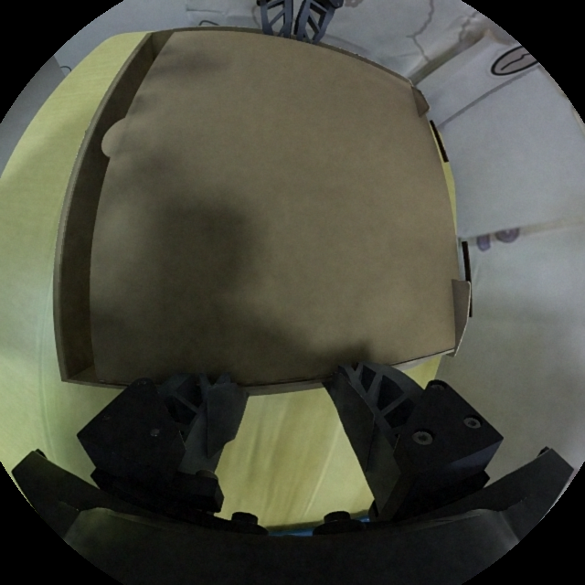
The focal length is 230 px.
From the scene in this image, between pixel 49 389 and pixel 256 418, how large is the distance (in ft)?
0.70

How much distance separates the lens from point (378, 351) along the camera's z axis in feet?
0.34

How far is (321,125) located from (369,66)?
104 millimetres

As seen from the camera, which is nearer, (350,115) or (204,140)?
(204,140)

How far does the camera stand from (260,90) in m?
0.09

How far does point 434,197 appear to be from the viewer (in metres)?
0.12

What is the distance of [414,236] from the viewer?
0.369 feet

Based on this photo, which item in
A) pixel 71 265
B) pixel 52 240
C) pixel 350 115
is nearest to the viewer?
pixel 71 265

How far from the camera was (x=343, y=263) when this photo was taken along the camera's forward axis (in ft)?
0.32

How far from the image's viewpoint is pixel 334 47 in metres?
0.11

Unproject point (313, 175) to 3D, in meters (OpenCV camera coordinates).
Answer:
(0.010, -0.053, 0.096)

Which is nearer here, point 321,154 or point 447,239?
point 321,154

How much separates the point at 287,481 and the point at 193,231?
0.24 meters

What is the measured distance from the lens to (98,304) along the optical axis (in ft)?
0.23

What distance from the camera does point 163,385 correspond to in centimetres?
6.9

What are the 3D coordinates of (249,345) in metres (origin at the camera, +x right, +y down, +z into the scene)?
(-0.016, 0.020, 0.087)

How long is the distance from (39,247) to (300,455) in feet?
1.08

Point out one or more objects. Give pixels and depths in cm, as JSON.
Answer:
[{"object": "brown cardboard pizza box", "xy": [243, 180], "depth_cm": 8.7}]
